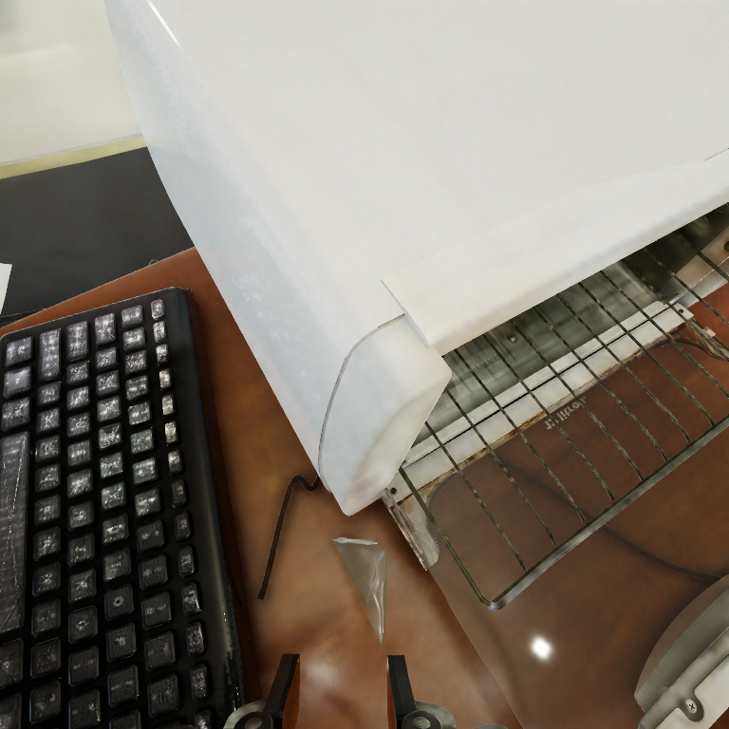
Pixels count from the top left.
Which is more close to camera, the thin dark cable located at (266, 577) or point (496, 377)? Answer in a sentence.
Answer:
Looking at the thin dark cable located at (266, 577) and point (496, 377), what sits nearer the lens is the thin dark cable located at (266, 577).
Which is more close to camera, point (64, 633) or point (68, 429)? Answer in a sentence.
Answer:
Looking at point (64, 633) and point (68, 429), what sits nearer the lens is point (64, 633).
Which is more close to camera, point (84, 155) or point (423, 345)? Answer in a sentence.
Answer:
Looking at point (84, 155) and point (423, 345), what sits nearer the lens is point (423, 345).
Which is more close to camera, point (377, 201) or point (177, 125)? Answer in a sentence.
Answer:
Looking at point (377, 201) and point (177, 125), what sits nearer the lens is point (377, 201).
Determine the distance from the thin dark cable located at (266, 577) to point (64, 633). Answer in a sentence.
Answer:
A string stretched from the thin dark cable located at (266, 577) to point (64, 633) would measure 10.5 cm.
